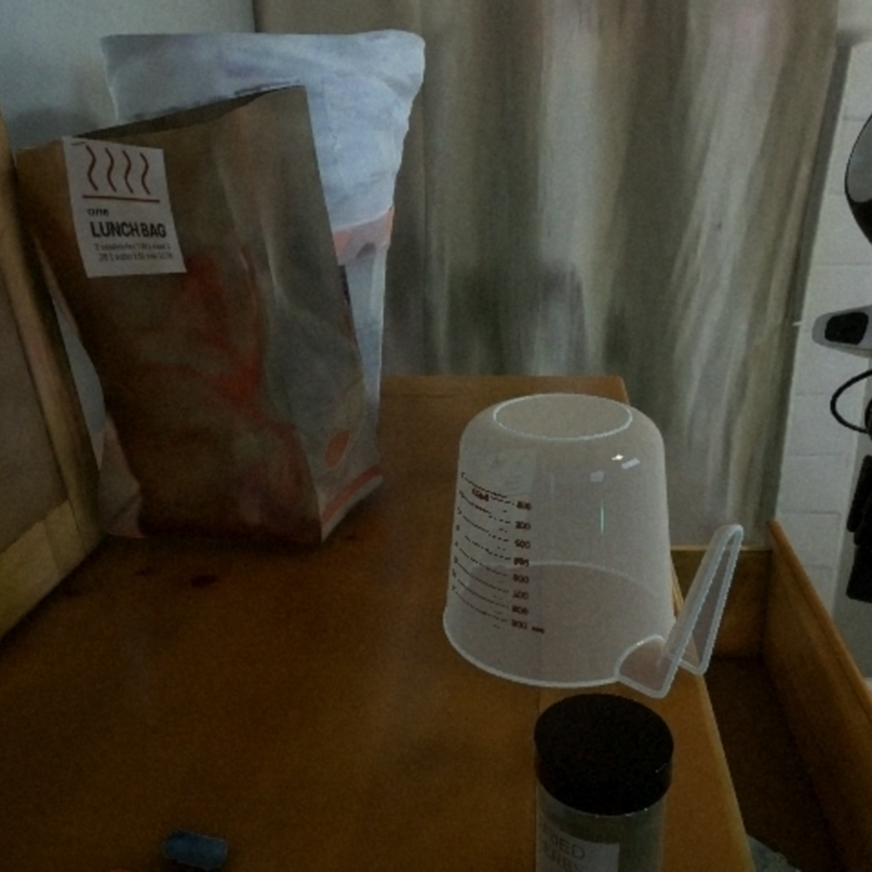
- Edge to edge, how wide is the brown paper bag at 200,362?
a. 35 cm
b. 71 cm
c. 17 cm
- c
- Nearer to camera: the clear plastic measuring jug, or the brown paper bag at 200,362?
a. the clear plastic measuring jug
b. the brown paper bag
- a
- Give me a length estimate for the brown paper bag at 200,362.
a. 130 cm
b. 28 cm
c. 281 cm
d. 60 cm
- b
